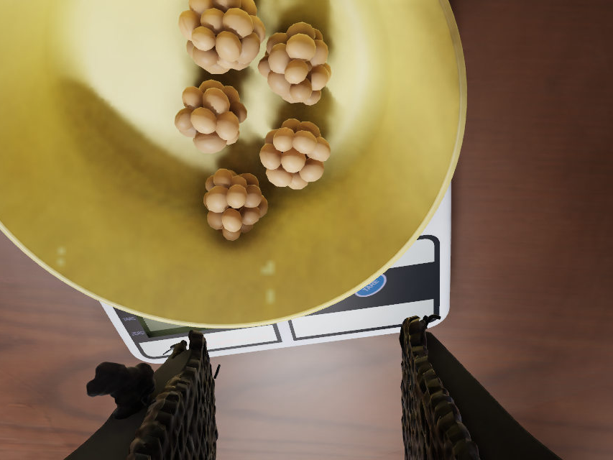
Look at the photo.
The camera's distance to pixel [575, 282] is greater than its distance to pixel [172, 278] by 101 mm.
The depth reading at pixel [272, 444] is 331 mm.
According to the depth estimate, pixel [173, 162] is 177 mm from the camera.
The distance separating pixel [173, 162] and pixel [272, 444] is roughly 218 mm.
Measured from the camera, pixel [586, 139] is 223 mm away.
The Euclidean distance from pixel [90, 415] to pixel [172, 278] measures 193 mm.
